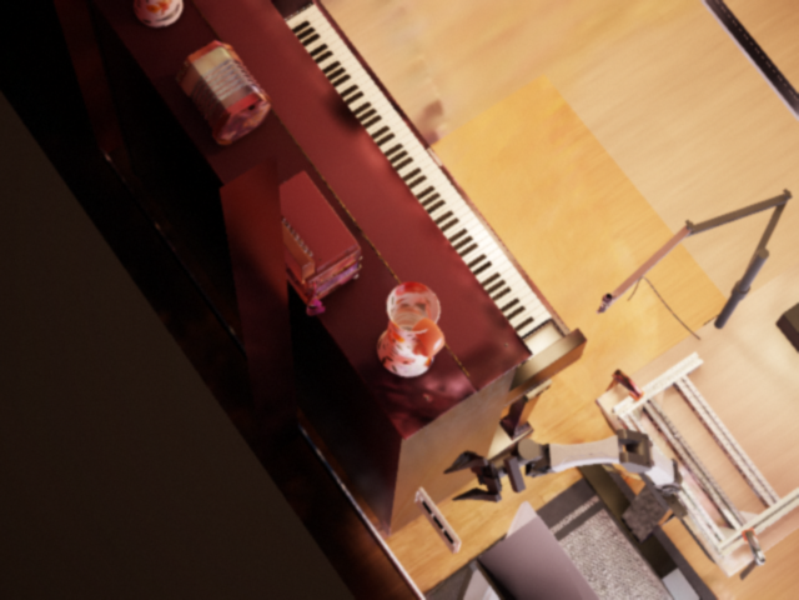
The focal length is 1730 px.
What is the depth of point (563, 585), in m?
3.38
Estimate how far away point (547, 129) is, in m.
6.01
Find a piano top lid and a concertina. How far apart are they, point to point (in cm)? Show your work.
Piano top lid: at (336, 146), depth ≈ 453.4 cm
Concertina: at (211, 75), depth ≈ 442.6 cm
Difference across the image ≈ 36.0 cm
Depth difference = 453.4 - 442.6 = 10.8 cm
Straight-line distance = √(difference across the image² + depth difference²) = √(36.0² + 10.8²) = 37.6 cm
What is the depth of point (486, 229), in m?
5.09
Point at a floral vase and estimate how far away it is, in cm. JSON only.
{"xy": [415, 321], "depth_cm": 426.7}
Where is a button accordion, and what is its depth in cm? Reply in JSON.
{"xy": [328, 261], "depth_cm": 418.4}
